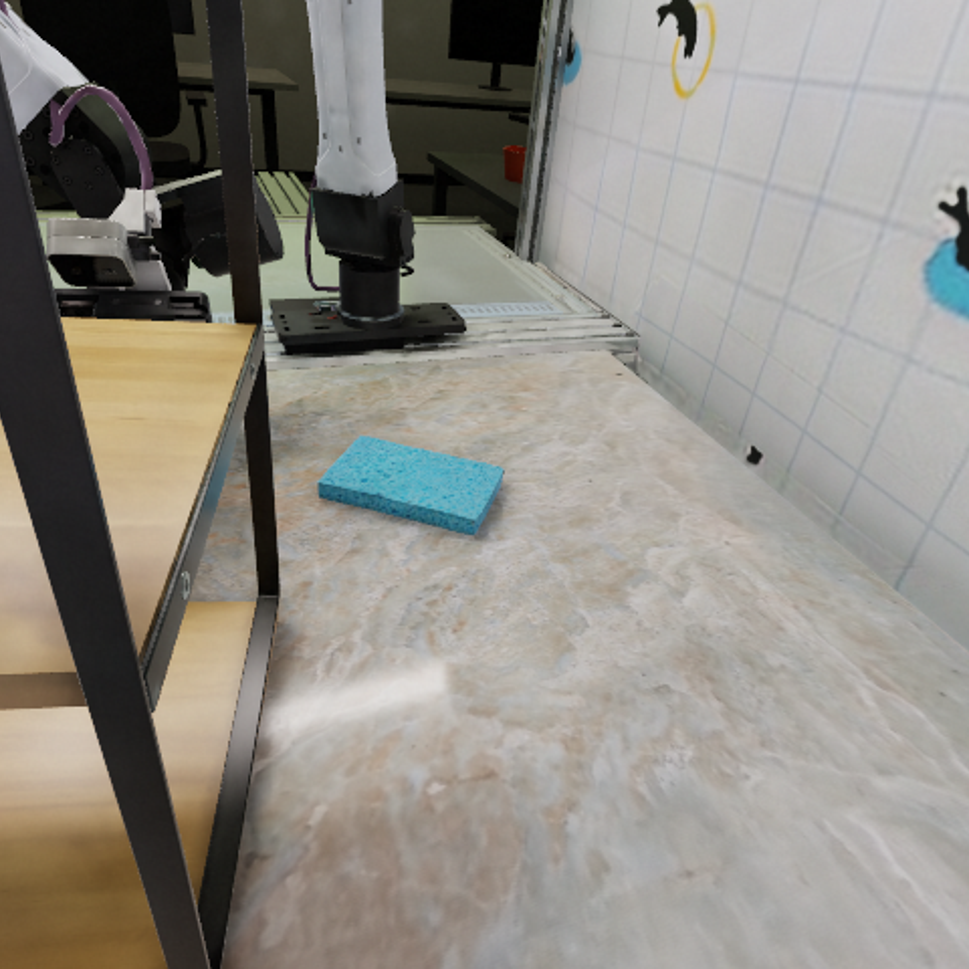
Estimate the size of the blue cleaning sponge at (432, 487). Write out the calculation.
Physical span ≈ 12.3 cm
Edges: (333, 463), (492, 502)
Apparent span = √((492 - 333)² + (502 - 463)²) = 164 px
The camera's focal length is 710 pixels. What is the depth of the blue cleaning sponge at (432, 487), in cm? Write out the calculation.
Depth = focal length · physical span / apparent span = 710 · 12.3 / 164 = 53.2 cm
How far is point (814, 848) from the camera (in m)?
0.324
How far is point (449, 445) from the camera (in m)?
0.594
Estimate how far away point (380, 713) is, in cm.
36.2
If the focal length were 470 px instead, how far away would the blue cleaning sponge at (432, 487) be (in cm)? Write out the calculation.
Depth = focal length · physical span / apparent span = 470 · 12.3 / 164 = 35.2 cm
